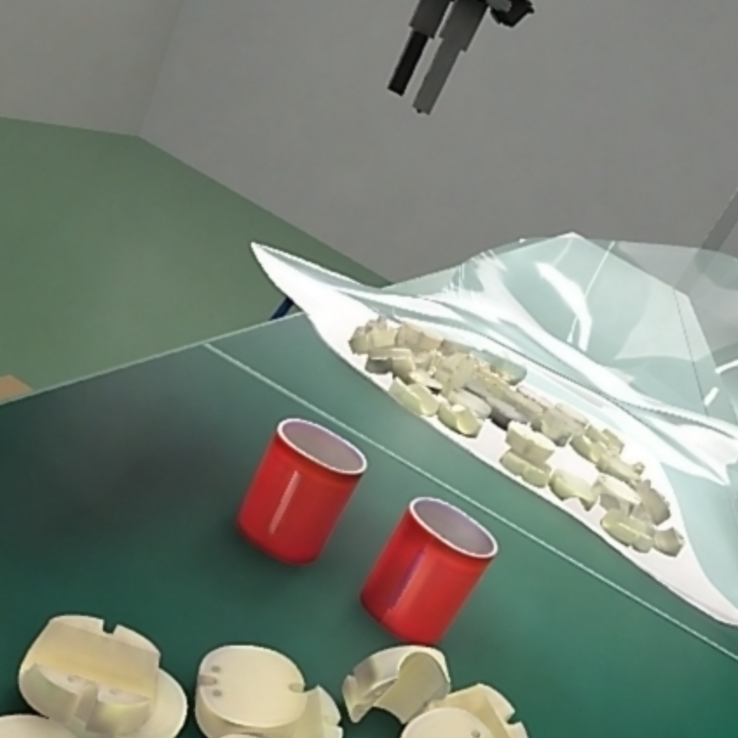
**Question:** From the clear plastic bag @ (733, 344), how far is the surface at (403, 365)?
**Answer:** ~41 centimeters.

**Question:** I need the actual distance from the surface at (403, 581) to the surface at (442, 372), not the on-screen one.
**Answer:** ~26 centimeters.

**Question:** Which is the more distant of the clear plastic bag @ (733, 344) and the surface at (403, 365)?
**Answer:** The clear plastic bag @ (733, 344).

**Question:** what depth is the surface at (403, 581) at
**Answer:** ~26 centimeters.

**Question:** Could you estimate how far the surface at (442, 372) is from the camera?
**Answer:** ~51 centimeters.

